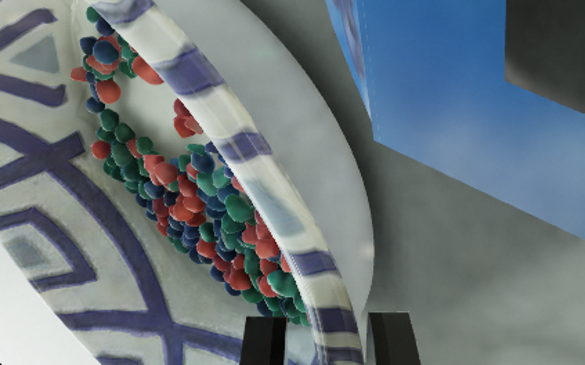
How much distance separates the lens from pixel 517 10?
6.6 centimetres

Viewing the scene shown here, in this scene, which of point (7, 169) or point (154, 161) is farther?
point (7, 169)

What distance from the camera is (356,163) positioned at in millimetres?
161

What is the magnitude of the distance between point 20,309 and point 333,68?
12.34 inches

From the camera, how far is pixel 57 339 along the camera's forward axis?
0.404 metres

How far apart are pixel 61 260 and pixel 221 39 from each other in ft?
0.388

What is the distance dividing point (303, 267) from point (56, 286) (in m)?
0.132

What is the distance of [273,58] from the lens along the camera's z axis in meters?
0.151

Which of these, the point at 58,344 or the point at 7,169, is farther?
the point at 58,344

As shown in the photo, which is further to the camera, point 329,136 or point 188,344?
point 188,344

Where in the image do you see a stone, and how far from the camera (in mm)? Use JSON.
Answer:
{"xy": [194, 203], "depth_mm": 207}

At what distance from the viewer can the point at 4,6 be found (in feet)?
0.656

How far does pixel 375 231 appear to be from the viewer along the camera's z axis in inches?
6.84

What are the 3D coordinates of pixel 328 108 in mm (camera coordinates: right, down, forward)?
(7, -13, 158)

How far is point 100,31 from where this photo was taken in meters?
0.192

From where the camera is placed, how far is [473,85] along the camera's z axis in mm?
75

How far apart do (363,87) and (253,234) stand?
103mm

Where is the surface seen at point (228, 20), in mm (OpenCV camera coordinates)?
(-11, -28, 150)
